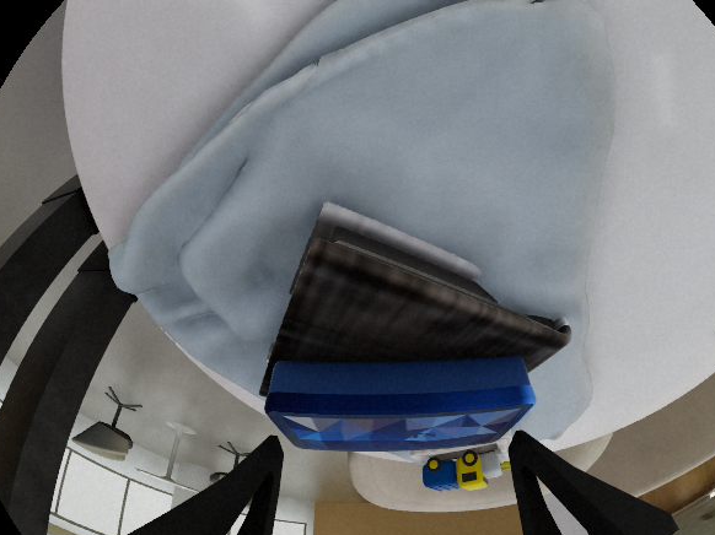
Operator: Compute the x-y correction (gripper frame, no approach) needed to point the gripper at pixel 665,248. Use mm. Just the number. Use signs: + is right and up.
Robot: [138, 83]
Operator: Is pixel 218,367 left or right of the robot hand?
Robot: left
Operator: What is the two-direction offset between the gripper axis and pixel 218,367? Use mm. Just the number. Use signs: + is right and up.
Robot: [-88, 16]
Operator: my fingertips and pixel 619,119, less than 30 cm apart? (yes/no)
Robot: yes
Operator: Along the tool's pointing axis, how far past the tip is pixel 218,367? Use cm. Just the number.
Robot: 3.0
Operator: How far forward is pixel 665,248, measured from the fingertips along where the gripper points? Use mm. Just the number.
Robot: 26
